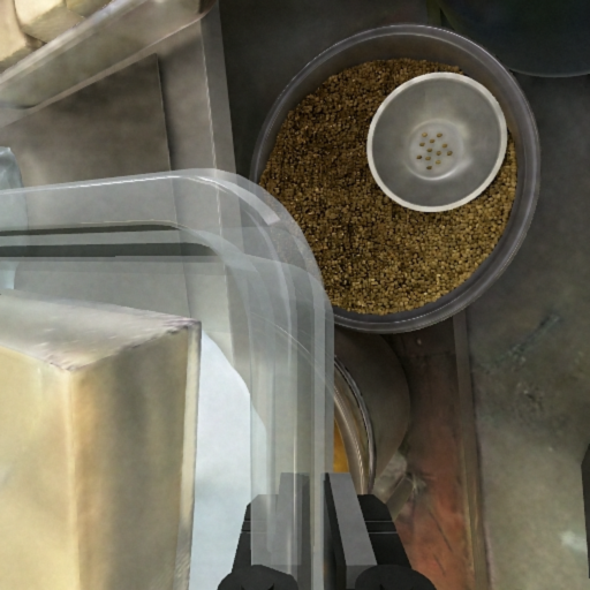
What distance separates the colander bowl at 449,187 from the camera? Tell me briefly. Approximately 95.4 cm.
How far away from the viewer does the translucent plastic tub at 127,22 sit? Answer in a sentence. I'd estimate 46.2 cm.
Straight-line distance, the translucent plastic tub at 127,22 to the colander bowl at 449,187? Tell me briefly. Estimated: 68.0 cm.
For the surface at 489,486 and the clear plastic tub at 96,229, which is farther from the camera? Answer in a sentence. I'd go with the surface at 489,486.
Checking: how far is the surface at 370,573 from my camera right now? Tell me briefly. Looks like 7.4 cm.
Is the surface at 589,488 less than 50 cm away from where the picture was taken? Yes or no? no
